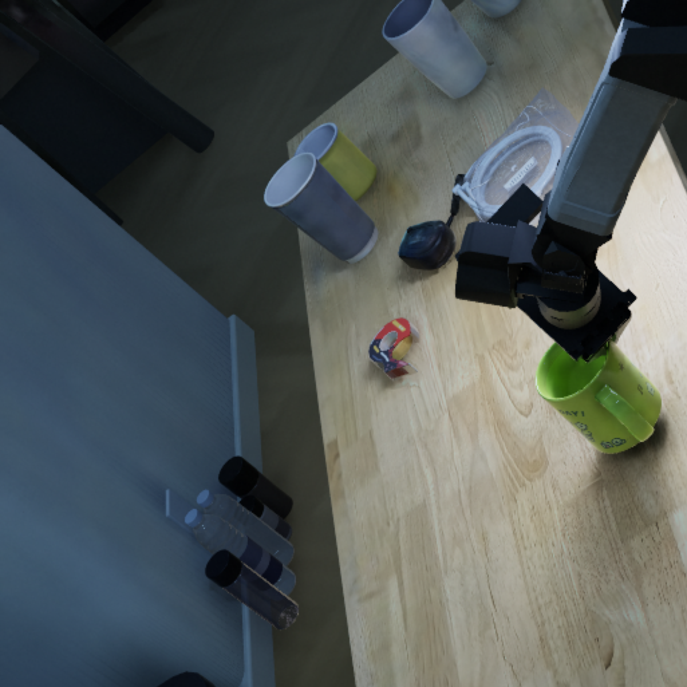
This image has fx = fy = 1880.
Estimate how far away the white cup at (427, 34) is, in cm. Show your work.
Physical size ≈ 14.6 cm
Endpoints: (397, 4), (477, 84)
Size in the image = √((477 - 397)² + (84 - 4)²) = 113 px
Distance = focal length × physical size / size in the image = 1880 × 14.6 / 113 = 242.9 cm
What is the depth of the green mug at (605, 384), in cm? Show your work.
Physical size ≈ 8.2 cm
Endpoints: (569, 421), (630, 360)
Size in the image = √((630 - 569)² + (421 - 360)²) = 86 px
Distance = focal length × physical size / size in the image = 1880 × 8.2 / 86 = 179.3 cm
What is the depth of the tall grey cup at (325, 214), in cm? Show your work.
Physical size ≈ 15.4 cm
Endpoints: (279, 168), (366, 255)
Size in the image = √((366 - 279)² + (255 - 168)²) = 123 px
Distance = focal length × physical size / size in the image = 1880 × 15.4 / 123 = 235.4 cm
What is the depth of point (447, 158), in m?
2.386
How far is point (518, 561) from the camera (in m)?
1.837
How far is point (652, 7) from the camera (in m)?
1.384
